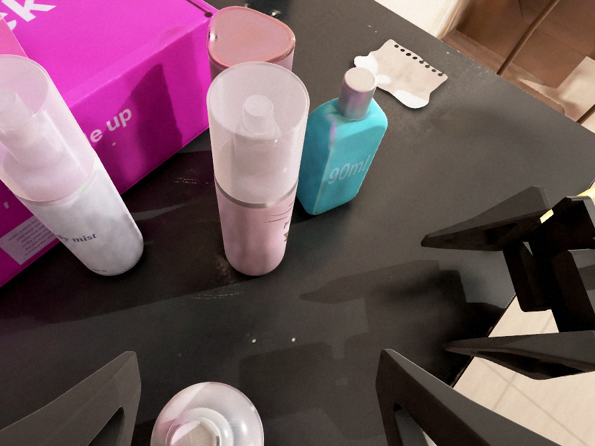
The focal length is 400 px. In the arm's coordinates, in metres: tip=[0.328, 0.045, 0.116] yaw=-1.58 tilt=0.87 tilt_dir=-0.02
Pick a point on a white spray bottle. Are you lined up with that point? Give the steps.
White spray bottle: pixel (93, 211)
Where the gripper would land if lowered straight down: (254, 405)
Gap right in the image ≈ -0.101 m
Gap up in the image ≈ 0.110 m
Image right, in the arm's axes = (cos(yaw), sin(yaw)) = (cos(-1.58), sin(-1.58)) = (-0.009, -1.000)
Image up, in the arm's axes = (-sin(yaw), cos(yaw)) = (1.000, -0.009)
Move = gap right × image right + gap up × image up = -0.101 × (-0.009, -1.000) + 0.110 × (1.000, -0.009) = (0.111, 0.100) m
Goal = tip + move = (0.328, 0.045) + (0.111, 0.100) = (0.439, 0.145) m
Distance to move = √(0.111² + 0.100²) = 0.149 m
Lined up (within 0.02 m)? 0.149 ≥ 0.02, so no
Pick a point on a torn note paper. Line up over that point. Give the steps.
Torn note paper: pixel (390, 75)
Where the gripper would land if lowered straight down: (254, 405)
Gap right in the image ≈ 0.151 m
Gap up in the image ≈ 0.337 m
Image right, in the arm's axes = (cos(yaw), sin(yaw)) = (cos(-1.58), sin(-1.58)) = (-0.009, -1.000)
Image up, in the arm's axes = (-sin(yaw), cos(yaw)) = (1.000, -0.009)
Move = gap right × image right + gap up × image up = 0.151 × (-0.009, -1.000) + 0.337 × (1.000, -0.009) = (0.336, -0.154) m
Goal = tip + move = (0.328, 0.045) + (0.336, -0.154) = (0.664, -0.109) m
Distance to move = √(0.336² + (-0.154)²) = 0.370 m
Lined up before the move (within 0.02 m)? 0.370 ≥ 0.02, so no
